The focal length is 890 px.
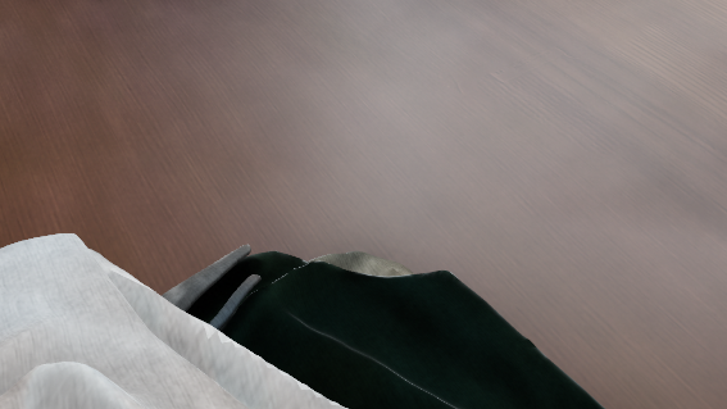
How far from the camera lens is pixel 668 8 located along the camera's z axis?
1.273ft

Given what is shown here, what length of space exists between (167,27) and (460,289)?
24.2 centimetres

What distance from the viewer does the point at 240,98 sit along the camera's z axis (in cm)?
36.6

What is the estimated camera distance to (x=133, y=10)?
1.411 feet

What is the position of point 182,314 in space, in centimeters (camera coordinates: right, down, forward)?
(-3.9, 2.4, 19.6)

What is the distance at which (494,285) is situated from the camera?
274 mm

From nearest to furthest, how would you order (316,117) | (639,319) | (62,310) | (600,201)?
(62,310)
(639,319)
(600,201)
(316,117)

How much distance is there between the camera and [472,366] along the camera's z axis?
0.21 m

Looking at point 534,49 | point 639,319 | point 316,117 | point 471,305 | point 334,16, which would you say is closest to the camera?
point 471,305

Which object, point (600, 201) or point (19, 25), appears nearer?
point (600, 201)

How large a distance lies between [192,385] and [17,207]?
0.18 meters

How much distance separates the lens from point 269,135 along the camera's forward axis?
1.130ft

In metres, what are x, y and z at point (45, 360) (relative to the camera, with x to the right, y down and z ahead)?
(-0.065, 0.032, 0.185)

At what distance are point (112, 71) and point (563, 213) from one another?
0.685ft

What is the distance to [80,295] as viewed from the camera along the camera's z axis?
0.658 feet

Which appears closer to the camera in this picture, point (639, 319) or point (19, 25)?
point (639, 319)

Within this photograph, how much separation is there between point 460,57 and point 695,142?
10.5cm

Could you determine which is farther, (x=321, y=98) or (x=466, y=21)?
(x=466, y=21)

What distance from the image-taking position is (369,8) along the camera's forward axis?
412 millimetres

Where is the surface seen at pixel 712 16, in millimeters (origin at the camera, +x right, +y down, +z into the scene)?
(151, -82, 380)

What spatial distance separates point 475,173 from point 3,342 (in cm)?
17.6

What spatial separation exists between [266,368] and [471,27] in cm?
24.6

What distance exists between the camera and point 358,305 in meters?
0.23
